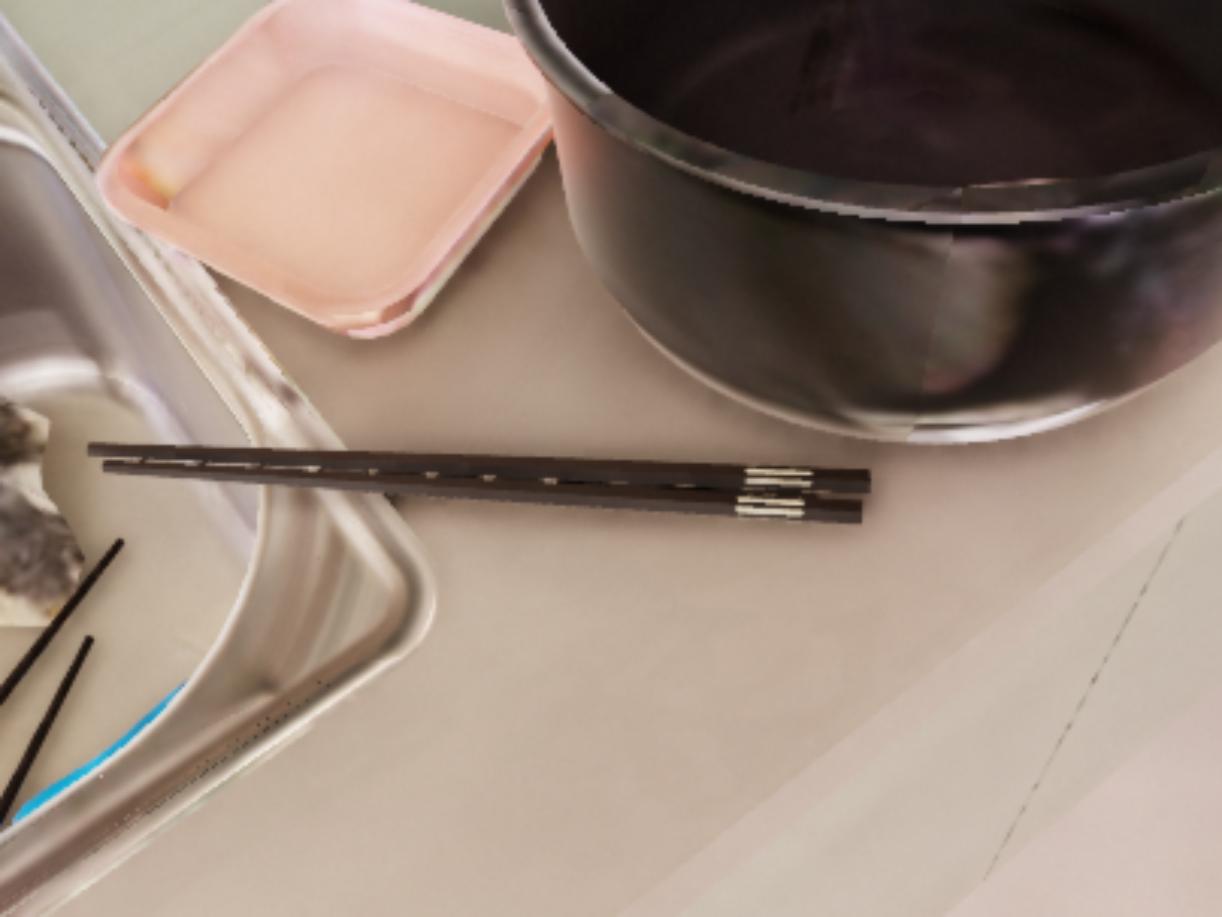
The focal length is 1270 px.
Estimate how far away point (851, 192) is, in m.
0.27
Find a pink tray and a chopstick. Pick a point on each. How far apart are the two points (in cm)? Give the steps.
Pink tray: at (400, 122), depth ≈ 48.5 cm
Chopstick: at (437, 461), depth ≈ 38.5 cm
Difference in the image plane ≈ 12.6 cm
Depth difference = 48.5 − 38.5 = 10.0 cm
Total distance = √(difference in the image plane² + depth difference²) = √(12.6² + 10.0²) = 16.1 cm
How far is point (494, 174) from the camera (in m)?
0.42
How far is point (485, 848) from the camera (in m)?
0.33
